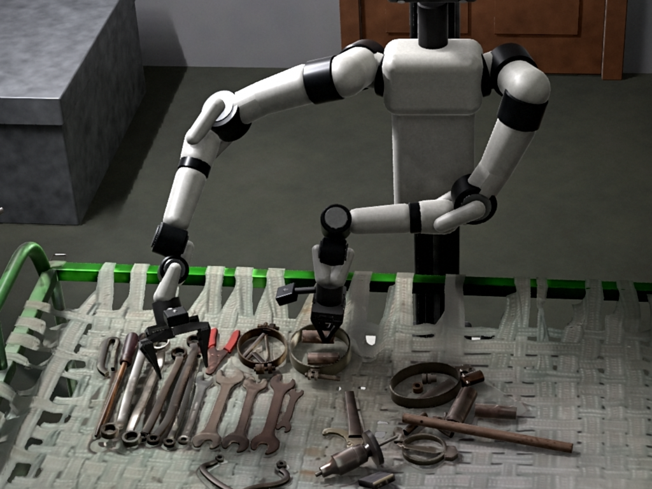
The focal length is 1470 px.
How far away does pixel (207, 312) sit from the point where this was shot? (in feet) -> 10.5
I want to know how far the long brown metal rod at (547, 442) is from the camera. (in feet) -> 9.2
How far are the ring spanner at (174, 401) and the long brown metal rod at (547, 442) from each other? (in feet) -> 2.5
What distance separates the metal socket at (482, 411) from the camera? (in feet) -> 9.5
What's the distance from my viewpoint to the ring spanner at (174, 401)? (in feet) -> 9.7
